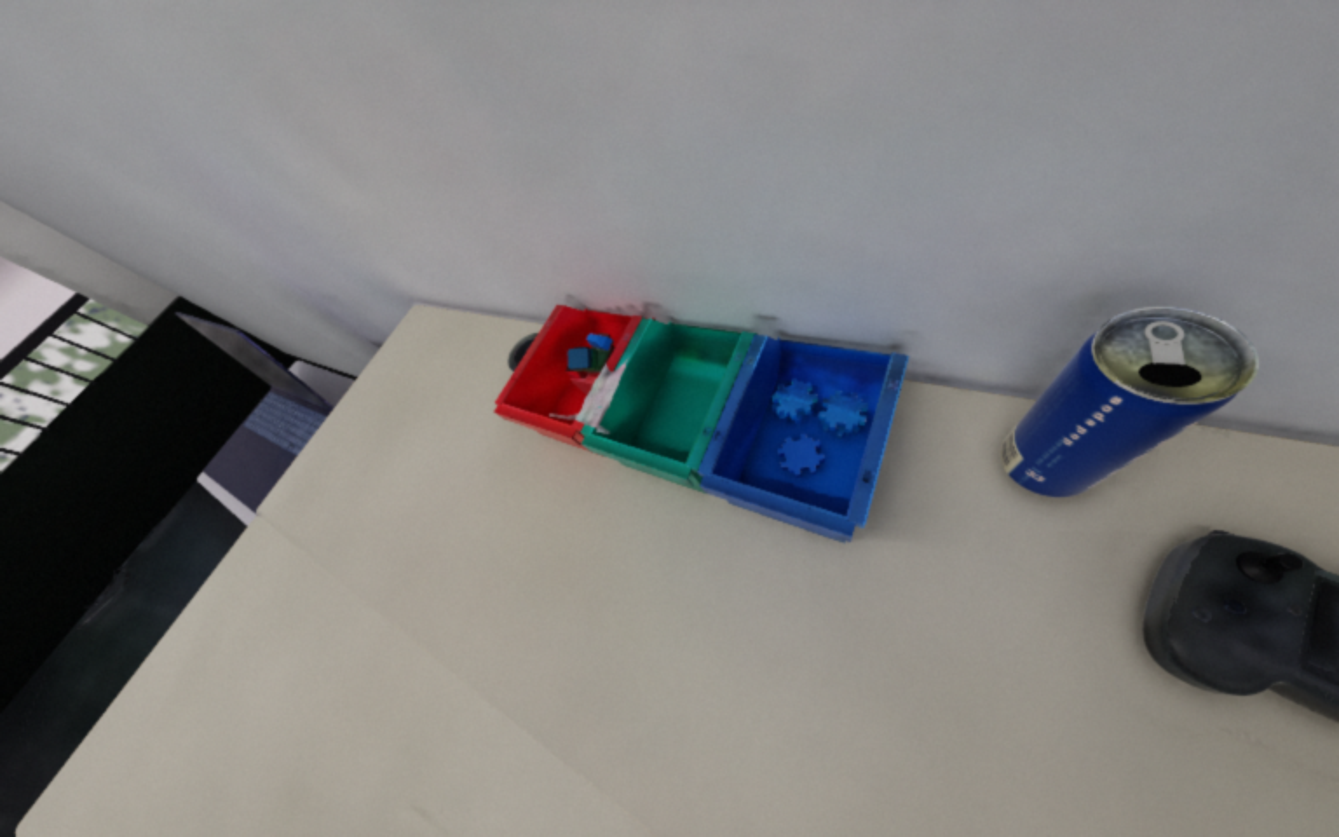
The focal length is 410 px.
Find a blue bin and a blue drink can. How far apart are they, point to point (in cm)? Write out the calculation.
Blue bin: at (855, 464), depth: about 35.9 cm
Blue drink can: at (1181, 379), depth: about 19.4 cm
Gap across the image: about 9.9 cm
Depth gap = 35.9 - 19.4 = 16.5 cm
Distance = sqrt(gap across the image^2 + depth gap^2) = sqrt(9.9^2 + 16.5^2) = 19.2 cm
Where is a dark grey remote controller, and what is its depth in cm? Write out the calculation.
Position in the image: (1289, 649)
Edge pixels: (1234, 695), (1271, 542)
Span in pixels = sqrt((1271 - 1234)^2 + (695 - 542)^2) = 157 px
Real span: about 8.7 cm
Distance = focal length * real span / span in pixels = 410 * 8.7 / 157 = 22.7 cm
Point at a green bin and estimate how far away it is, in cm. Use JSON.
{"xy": [684, 382], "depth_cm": 46.1}
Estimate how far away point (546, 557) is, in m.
0.420
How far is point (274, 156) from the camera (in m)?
0.489
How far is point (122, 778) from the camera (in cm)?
46.8
